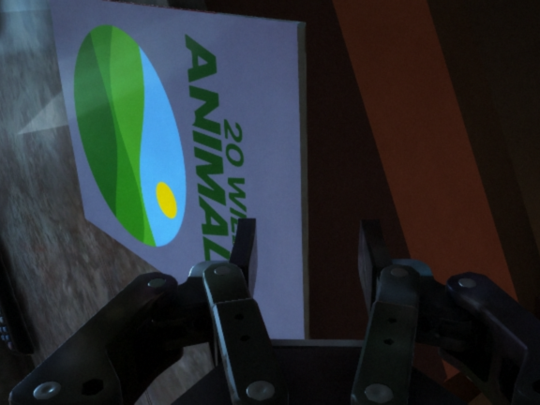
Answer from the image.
What's the z-distance of the spot at pixel (129, 360) from the camera?
(1) 3.5cm
(2) 7.5cm
(3) 16.0cm
=> 3
Judging from the image, how far is the spot at pixel (456, 41) from the spot at pixel (177, 225)?
(1) 95.4cm
(2) 27.2cm
(3) 50.9cm
=> 2
Can you tell how far the spot at pixel (325, 391) is from the camera?
(1) 13.4cm
(2) 7.5cm
(3) 4.2cm
(4) 2.4cm
=> 1
Between the spot at pixel (7, 187) and the spot at pixel (177, 225), what's closest to the camera?
(1) the spot at pixel (7, 187)
(2) the spot at pixel (177, 225)
=> 2
Need depth of the spot at pixel (456, 41) from the camera.
(1) 45.7cm
(2) 30.6cm
(3) 13.7cm
(4) 20.4cm
=> 1
What's the distance to the spot at pixel (352, 258) from the camera position?
(1) 74.6cm
(2) 36.8cm
(3) 18.2cm
=> 2
